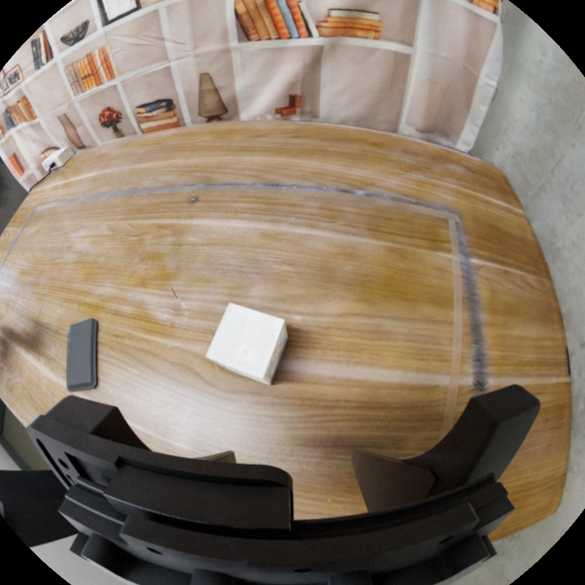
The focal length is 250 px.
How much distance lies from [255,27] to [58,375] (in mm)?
700

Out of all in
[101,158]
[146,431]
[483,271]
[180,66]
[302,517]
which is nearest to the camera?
[302,517]

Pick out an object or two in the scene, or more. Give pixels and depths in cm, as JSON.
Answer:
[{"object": "card holder", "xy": [76, 361], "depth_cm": 23.9}, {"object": "white power outlet box", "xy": [49, 165], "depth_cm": 51.5}, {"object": "white cube", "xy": [243, 336], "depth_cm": 20.7}]

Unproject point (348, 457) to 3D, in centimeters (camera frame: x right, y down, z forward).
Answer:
(5.4, 15.8, 20.2)

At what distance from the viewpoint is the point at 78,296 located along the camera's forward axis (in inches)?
11.48

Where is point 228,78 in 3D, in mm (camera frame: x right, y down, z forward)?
(-141, -475, 402)

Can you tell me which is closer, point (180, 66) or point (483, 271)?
point (483, 271)

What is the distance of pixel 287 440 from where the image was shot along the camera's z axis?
212 mm

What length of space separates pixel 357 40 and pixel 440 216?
39.2 centimetres

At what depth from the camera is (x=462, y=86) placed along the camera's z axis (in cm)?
31.6

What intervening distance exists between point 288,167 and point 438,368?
0.373 m

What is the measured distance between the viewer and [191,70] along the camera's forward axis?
1.233 feet

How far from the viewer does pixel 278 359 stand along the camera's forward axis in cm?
24.6

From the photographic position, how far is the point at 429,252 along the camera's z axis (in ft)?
1.000

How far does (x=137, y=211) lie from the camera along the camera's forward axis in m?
0.364

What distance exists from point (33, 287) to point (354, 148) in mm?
690

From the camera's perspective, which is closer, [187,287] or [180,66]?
[187,287]

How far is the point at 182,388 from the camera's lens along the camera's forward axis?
23.6 centimetres
